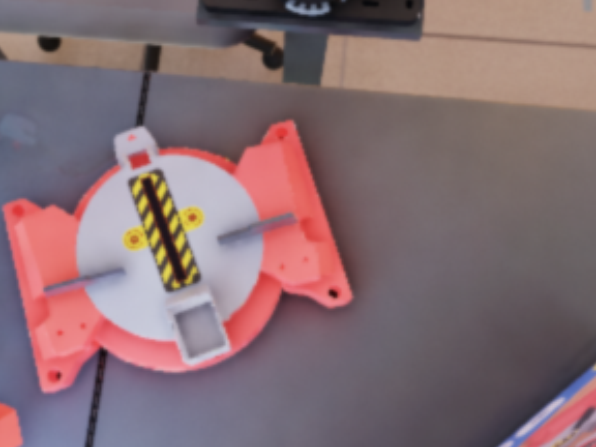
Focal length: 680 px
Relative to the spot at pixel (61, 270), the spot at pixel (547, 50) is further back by 0.911 m.
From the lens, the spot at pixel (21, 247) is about 0.544 m away.
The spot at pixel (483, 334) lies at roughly 0.576 m from the camera.
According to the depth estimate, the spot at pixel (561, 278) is 0.591 m from the camera.
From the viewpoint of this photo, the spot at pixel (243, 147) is 0.605 m away.
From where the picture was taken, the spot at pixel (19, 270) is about 0.542 m away.
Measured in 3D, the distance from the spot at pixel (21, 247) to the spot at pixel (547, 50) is 1.212 m.
